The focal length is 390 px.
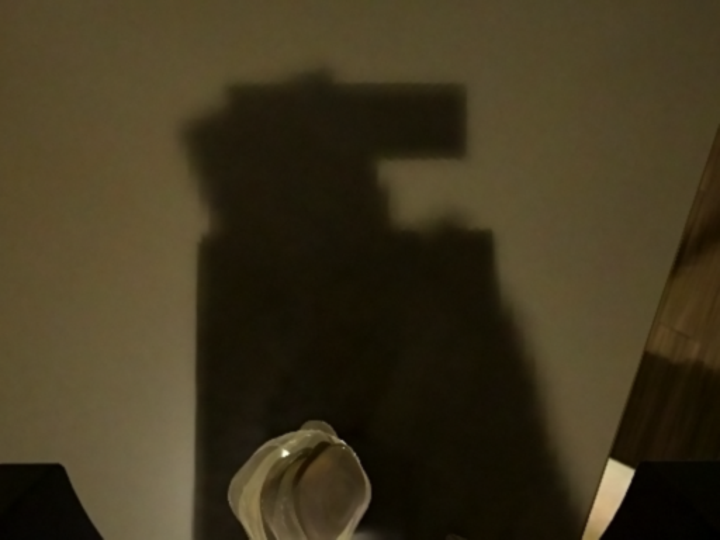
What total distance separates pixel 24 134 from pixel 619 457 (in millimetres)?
1411

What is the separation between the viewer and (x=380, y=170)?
0.536ft

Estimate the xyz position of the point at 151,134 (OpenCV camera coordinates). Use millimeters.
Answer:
(-83, -54, 155)

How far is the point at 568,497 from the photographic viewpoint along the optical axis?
0.157 meters

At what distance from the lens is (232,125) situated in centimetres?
15.9

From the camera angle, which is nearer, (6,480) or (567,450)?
(6,480)

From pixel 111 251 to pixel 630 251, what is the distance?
21.5 cm

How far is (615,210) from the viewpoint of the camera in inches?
6.79

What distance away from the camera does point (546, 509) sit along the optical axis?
155 millimetres

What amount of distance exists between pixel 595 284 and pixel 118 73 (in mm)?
216

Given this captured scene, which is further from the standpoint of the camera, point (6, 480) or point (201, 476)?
point (201, 476)

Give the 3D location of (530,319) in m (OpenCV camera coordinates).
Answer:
(0.072, 0.021, 0.163)

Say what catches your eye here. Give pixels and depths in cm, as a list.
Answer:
- wrapped snack [277,481]: 11.9 cm

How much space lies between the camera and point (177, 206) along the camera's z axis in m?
0.153

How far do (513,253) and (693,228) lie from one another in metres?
1.423

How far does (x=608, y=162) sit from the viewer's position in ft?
0.573

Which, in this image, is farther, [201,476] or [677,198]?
[677,198]

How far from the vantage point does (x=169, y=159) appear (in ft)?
0.509
